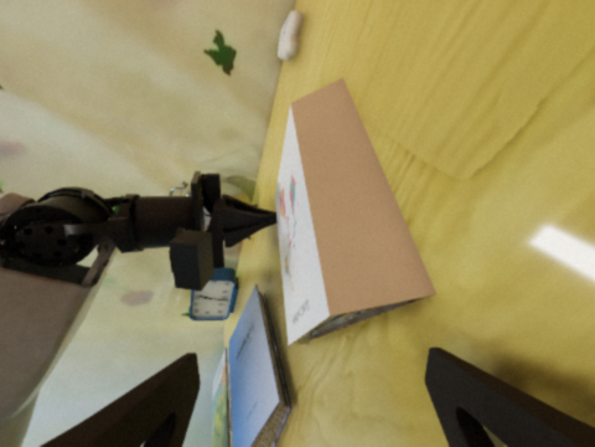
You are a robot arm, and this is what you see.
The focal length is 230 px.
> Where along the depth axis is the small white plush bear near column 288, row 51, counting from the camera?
approximately 30.9 cm
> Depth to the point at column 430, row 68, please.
approximately 11.1 cm
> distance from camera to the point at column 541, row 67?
approximately 7.2 cm
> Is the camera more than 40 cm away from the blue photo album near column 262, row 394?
no
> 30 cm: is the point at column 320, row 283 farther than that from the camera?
no
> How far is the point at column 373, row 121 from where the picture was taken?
approximately 14.7 cm
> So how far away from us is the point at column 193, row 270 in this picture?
approximately 18.4 cm
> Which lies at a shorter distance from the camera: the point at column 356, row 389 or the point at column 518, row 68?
the point at column 518, row 68
